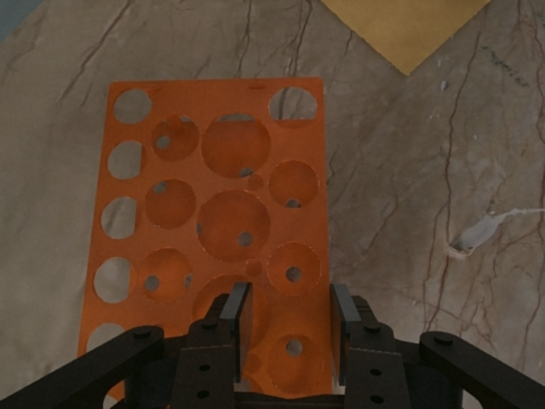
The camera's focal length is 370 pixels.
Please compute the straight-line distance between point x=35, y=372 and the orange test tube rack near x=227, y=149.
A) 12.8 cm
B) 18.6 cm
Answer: B)
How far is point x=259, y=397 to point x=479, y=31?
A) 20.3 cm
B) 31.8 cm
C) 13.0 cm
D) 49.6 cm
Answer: B)
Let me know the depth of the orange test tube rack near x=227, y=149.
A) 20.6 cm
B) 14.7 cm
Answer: A)
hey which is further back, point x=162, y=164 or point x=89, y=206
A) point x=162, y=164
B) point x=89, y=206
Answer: B)
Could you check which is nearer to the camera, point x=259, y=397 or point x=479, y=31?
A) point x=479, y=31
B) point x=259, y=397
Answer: B)
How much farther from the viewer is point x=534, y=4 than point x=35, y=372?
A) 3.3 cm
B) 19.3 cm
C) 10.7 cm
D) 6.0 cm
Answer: D)
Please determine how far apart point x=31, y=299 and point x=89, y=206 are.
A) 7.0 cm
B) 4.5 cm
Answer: A)
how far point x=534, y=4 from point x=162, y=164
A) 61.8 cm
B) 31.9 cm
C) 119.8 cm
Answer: B)
